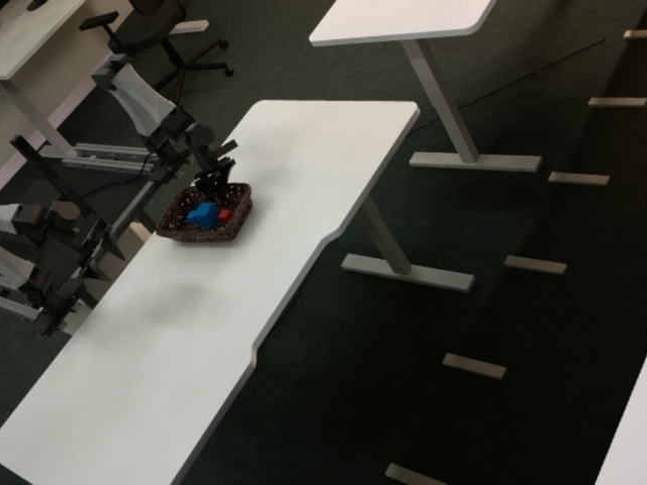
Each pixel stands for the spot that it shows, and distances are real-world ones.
Checking: how far is the spot at pixel (x=257, y=208) from the spot at pixel (x=35, y=441)?
Answer:
0.87 m
From this vantage point, how far off is the spot at pixel (x=587, y=46)?
Answer:
3.33 m
Depth to the spot at pixel (x=512, y=82), please.
Answer:
3.43 m
